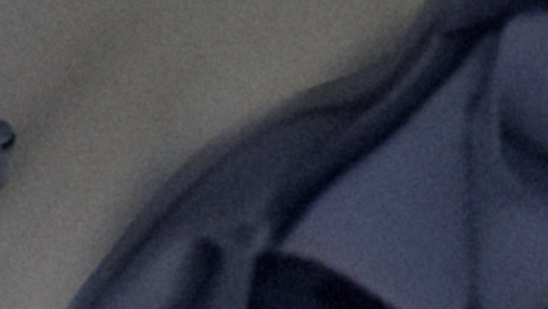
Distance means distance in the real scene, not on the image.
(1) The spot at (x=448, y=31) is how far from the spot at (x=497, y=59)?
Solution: 2.2 centimetres
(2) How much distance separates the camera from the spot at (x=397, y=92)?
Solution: 76.1 centimetres
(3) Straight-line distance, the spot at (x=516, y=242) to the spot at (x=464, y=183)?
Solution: 2.9 centimetres
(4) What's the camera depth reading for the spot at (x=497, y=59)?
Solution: 75.9 centimetres
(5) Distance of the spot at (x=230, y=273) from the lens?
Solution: 72.2 centimetres
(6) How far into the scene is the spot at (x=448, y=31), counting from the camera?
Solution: 76.8 centimetres
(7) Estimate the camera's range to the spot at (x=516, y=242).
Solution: 73.4 centimetres
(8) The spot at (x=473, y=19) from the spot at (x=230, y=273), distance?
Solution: 13.7 centimetres
